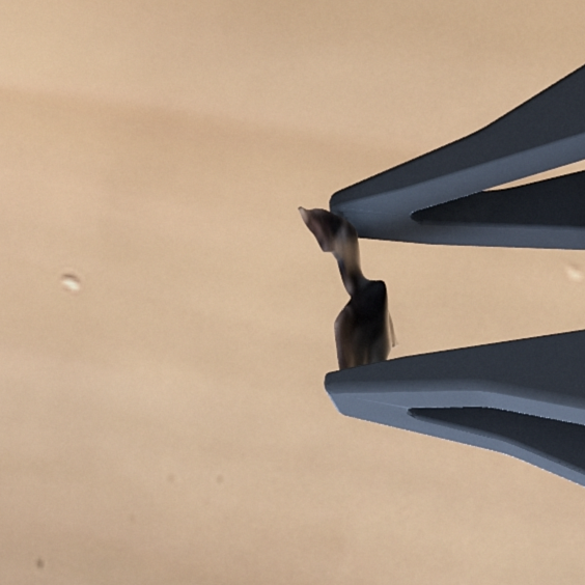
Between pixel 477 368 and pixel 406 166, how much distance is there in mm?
46

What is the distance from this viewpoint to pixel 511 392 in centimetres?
49.2

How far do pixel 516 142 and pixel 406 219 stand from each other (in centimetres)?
3.3

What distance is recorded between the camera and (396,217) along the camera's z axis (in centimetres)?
53.2

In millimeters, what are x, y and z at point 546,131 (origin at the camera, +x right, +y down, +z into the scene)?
(46, -29, 506)

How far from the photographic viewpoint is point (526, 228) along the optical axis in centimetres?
53.8

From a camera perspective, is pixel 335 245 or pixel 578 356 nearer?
pixel 578 356

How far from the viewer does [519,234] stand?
541 millimetres

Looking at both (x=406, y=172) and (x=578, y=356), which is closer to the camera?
(x=578, y=356)

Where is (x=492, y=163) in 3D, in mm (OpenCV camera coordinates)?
(36, -24, 511)

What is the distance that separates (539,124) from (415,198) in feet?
0.099

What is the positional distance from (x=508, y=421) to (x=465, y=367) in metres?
0.027

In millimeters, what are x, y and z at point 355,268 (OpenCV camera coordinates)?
(12, -5, 535)

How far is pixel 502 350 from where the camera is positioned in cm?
49.5

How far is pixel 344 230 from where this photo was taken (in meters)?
0.530

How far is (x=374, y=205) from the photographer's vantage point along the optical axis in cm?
52.8

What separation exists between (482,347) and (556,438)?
3.3 centimetres

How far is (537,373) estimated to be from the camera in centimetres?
48.9

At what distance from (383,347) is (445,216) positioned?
0.028 metres

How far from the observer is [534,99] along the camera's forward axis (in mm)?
510

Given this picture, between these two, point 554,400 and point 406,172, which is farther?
point 406,172
